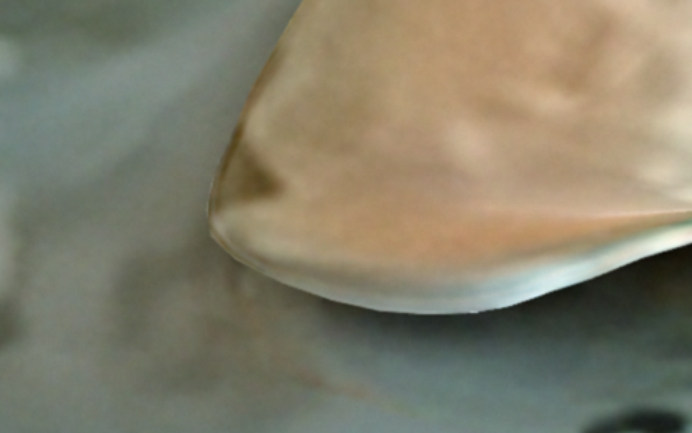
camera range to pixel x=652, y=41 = 418 mm
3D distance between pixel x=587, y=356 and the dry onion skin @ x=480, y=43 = 45 mm
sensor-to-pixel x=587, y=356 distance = 391 mm
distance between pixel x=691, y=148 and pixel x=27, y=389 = 76 mm
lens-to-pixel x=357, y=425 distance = 384 mm
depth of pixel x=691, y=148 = 409 mm
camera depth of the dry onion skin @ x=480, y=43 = 421 mm
